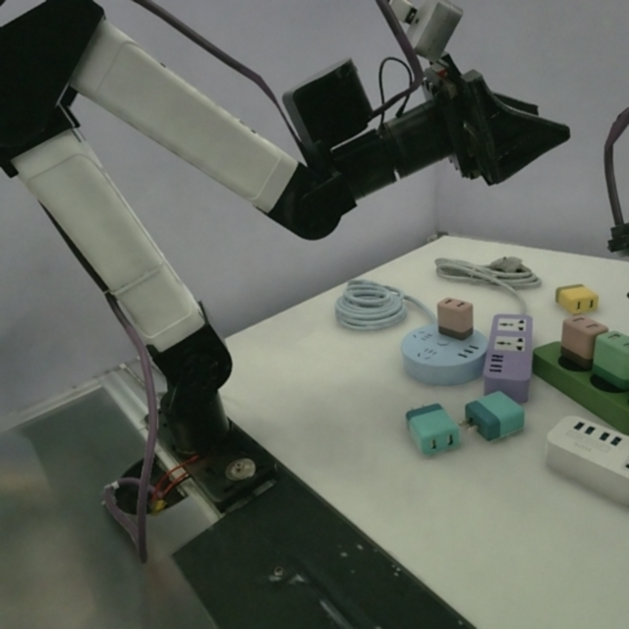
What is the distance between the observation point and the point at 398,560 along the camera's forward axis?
374 mm

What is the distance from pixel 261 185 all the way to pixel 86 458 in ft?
1.258

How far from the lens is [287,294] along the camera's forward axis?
0.924 metres

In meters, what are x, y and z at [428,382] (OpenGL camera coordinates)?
(0.141, -0.085, -0.577)

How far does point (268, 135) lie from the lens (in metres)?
0.815

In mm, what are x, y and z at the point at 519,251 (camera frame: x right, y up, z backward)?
(410, 127, -932)

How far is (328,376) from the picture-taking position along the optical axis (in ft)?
2.066

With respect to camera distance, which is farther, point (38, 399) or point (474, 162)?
point (38, 399)

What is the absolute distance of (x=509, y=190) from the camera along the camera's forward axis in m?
0.979

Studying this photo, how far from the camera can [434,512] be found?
0.409 meters

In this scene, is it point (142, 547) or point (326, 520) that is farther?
point (326, 520)

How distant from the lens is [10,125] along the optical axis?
326mm

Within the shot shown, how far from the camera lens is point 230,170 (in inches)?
15.92

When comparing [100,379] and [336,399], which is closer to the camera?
[336,399]

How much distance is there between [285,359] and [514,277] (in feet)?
1.402

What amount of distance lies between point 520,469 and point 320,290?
1.974ft

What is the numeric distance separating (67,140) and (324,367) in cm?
41.7
